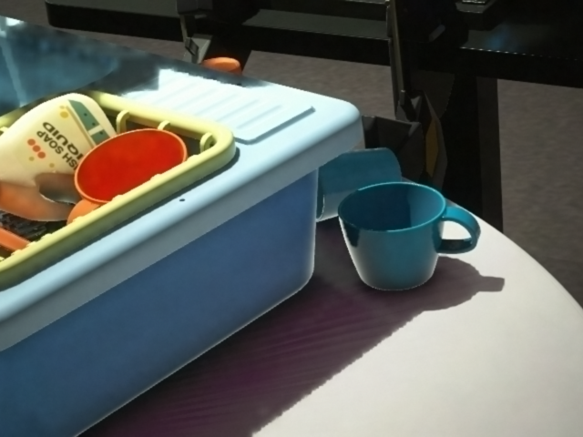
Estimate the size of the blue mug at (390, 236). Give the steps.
Physical span ~ 6.6 cm
Opposite edges: (349, 250), (467, 211)
Apparent span = sqrt((467 - 349)**2 + (250 - 211)**2) = 124 px
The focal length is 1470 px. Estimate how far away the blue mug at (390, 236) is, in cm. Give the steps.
Depth = focal length * physical span / apparent span = 1470 * 6.6 / 124 = 78.2 cm
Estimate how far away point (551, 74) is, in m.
1.179
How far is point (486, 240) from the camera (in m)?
0.829
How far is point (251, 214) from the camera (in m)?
0.735
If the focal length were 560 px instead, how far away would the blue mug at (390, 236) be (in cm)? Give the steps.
Depth = focal length * physical span / apparent span = 560 * 6.6 / 124 = 29.8 cm
